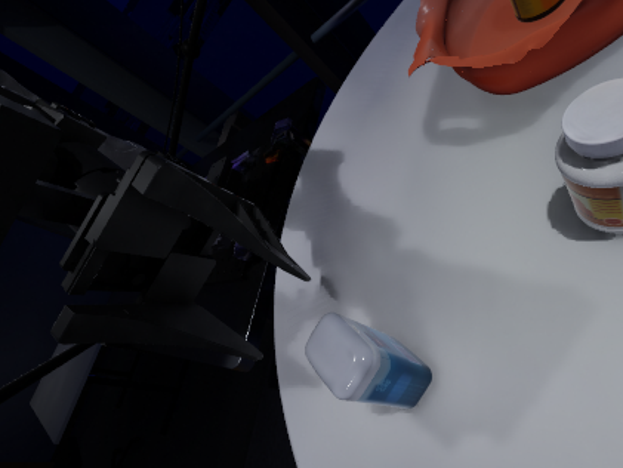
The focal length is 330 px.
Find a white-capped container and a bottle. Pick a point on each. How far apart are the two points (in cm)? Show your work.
White-capped container: at (335, 359), depth ≈ 22.4 cm
Bottle: at (592, 187), depth ≈ 18.7 cm
Gap in the image plane ≈ 18.2 cm
Depth gap = 22.4 − 18.7 = 3.7 cm
Total distance = √(gap in the image plane² + depth gap²) = √(18.2² + 3.7²) = 18.6 cm
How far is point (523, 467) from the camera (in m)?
0.212
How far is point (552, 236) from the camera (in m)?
0.253
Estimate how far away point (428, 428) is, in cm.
26.0
